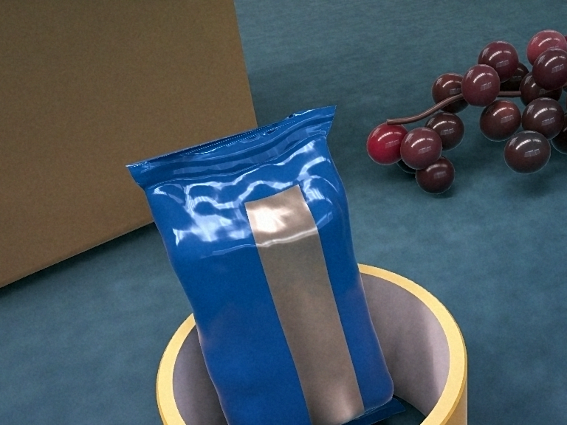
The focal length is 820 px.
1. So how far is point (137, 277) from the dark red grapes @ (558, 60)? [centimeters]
20.8
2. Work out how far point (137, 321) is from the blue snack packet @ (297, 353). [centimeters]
12.0
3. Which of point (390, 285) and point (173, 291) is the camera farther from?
point (173, 291)
